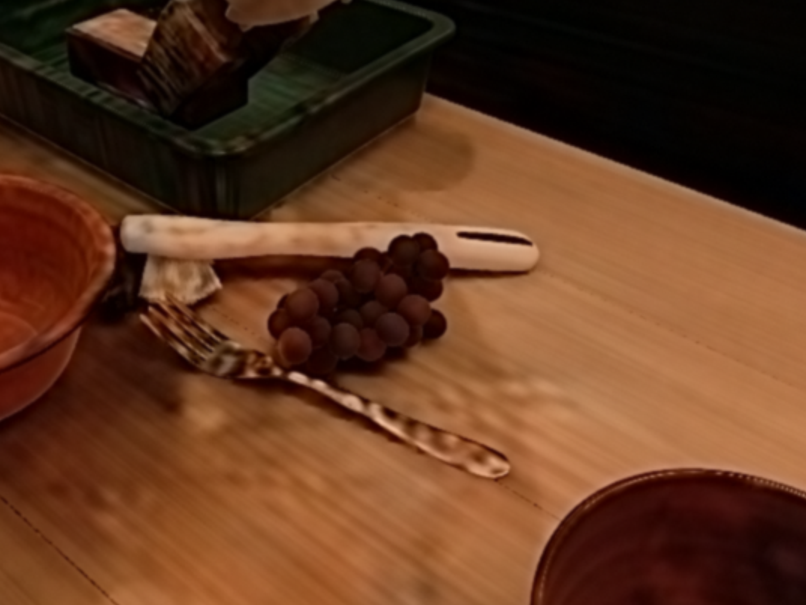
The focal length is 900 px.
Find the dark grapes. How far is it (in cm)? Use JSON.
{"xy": [381, 301], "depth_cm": 46.0}
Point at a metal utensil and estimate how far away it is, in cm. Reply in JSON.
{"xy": [239, 358], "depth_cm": 46.6}
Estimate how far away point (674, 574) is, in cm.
33.1
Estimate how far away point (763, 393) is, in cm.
45.3
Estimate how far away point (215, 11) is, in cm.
50.0
